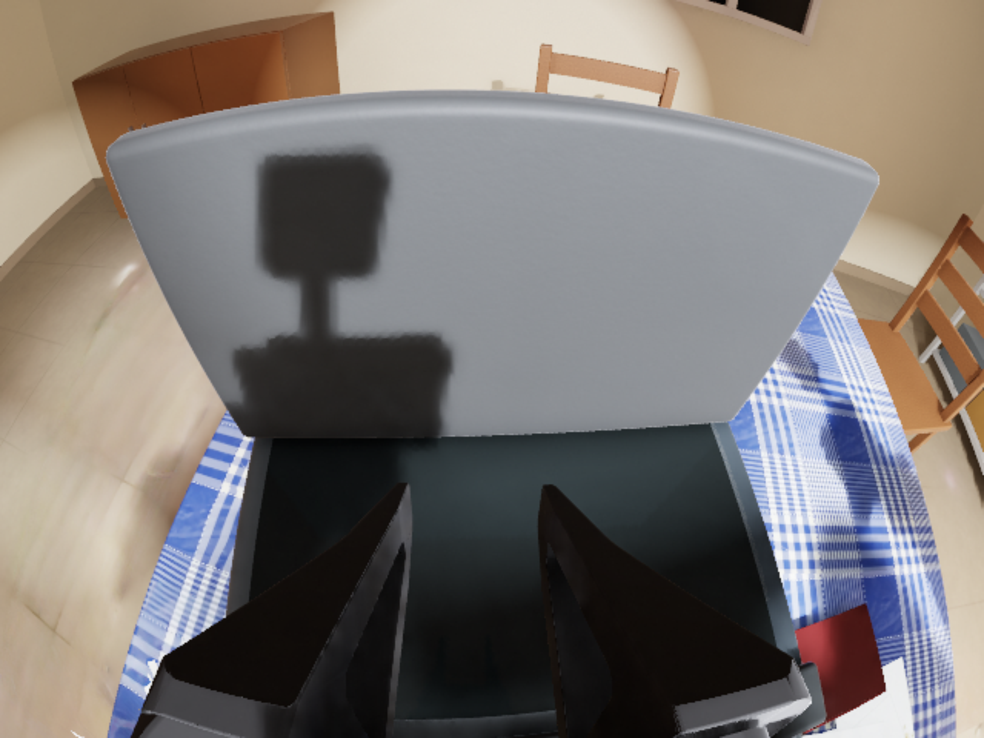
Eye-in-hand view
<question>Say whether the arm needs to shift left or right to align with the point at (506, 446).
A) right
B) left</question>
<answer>A</answer>
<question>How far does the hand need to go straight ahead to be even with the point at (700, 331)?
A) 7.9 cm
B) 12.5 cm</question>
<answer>B</answer>
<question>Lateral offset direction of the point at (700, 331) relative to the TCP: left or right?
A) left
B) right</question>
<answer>B</answer>
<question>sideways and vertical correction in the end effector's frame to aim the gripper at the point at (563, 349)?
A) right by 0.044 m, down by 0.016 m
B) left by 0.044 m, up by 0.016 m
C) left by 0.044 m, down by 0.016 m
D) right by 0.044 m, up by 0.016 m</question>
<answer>A</answer>
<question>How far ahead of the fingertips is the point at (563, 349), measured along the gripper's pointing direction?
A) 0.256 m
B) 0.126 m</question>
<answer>B</answer>
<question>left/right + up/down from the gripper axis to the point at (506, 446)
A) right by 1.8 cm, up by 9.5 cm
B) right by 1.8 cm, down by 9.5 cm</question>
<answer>B</answer>
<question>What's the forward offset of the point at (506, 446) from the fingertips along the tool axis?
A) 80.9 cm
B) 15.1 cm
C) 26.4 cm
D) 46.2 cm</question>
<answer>B</answer>
